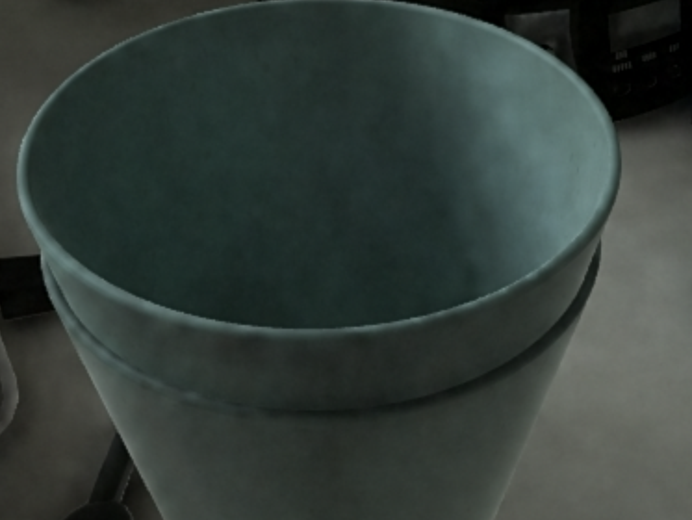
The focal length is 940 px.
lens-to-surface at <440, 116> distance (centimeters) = 18.0
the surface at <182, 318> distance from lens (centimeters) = 11.1
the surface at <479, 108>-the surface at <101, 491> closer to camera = surface at <479, 108>
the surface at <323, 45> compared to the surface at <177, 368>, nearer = surface at <177, 368>
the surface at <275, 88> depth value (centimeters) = 18.2
